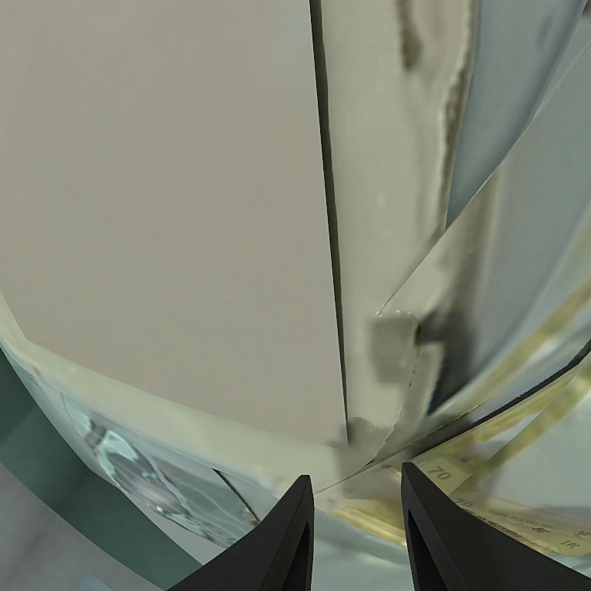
Getting the TCP in line with the surface at column 175, row 212 takes 3.2 inches to the left and 3.1 inches up.
The fingertips would draw even with the surface at column 270, row 454 after a forward move of 5.6 inches.
My fingers reach the surface at column 429, row 213 once I move 1.2 inches to the right, 3.1 inches up and 2.5 inches forward.
The left-right offset of the surface at column 270, row 454 with respect to the end effector is 2.4 inches to the left.
Only counting the approach direction, the surface at column 175, row 212 is forward of the fingertip plane by 3.0 inches.
